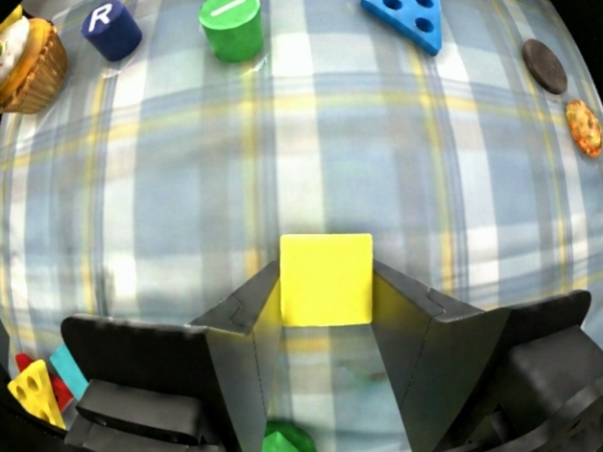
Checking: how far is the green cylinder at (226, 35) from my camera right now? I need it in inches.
Somewhere near 4.1 in.
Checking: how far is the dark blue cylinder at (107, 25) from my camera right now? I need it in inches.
Somewhere near 3.9 in.
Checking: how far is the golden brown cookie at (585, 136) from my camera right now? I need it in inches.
Somewhere near 4.9 in.
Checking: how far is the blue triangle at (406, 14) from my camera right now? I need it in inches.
Somewhere near 4.8 in.
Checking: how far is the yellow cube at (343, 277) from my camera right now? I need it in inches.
Somewhere near 3.6 in.
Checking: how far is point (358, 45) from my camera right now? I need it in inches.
Somewhere near 5.1 in.
